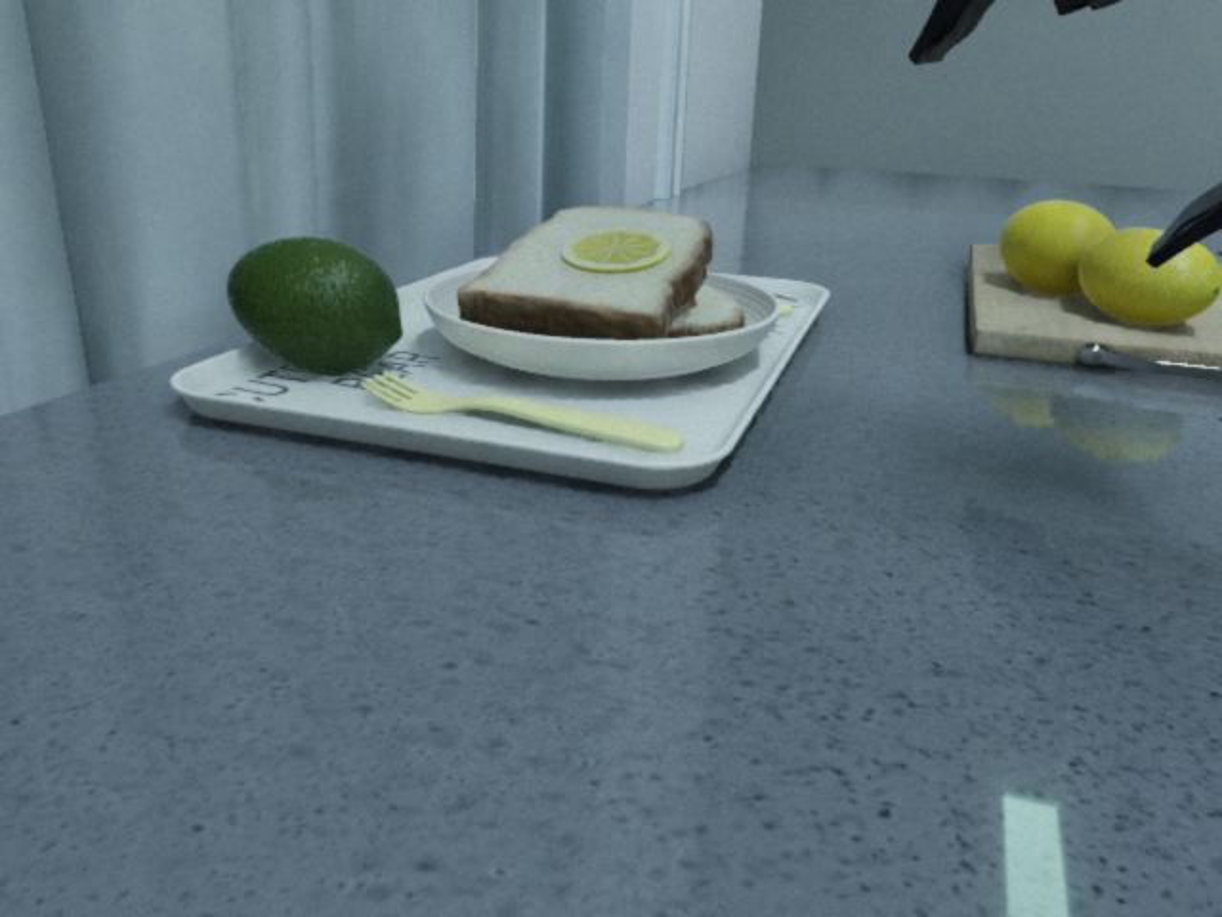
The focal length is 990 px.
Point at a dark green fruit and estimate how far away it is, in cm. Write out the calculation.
Position in the image: (296, 318)
Endpoints: (231, 306), (399, 306)
Size in the image = 399 - 231 = 168 px
Actual size ≈ 8.0 cm
Depth = focal length * actual size / size in the image = 990 * 8.0 / 168 = 47.1 cm
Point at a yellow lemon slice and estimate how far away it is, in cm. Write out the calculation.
Position in the image: (650, 247)
Endpoints: (559, 251), (670, 251)
Size in the image = 670 - 559 = 111 px
Actual size ≈ 5.8 cm
Depth = focal length * actual size / size in the image = 990 * 5.8 / 111 = 51.7 cm
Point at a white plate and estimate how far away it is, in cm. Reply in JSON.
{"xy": [581, 358], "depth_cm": 46.6}
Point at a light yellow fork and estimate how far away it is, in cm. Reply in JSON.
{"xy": [610, 428], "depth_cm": 42.1}
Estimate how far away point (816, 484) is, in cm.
39.9
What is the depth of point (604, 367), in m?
0.471
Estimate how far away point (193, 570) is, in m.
0.317
